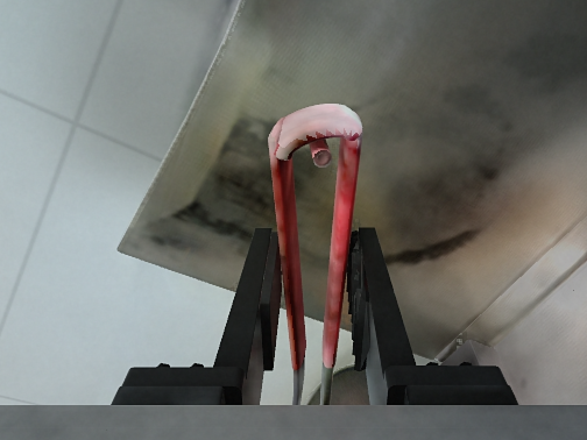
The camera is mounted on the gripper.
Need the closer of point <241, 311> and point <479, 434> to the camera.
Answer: point <479, 434>
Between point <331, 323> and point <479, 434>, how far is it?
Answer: 105 mm
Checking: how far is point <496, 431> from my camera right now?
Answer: 94 mm
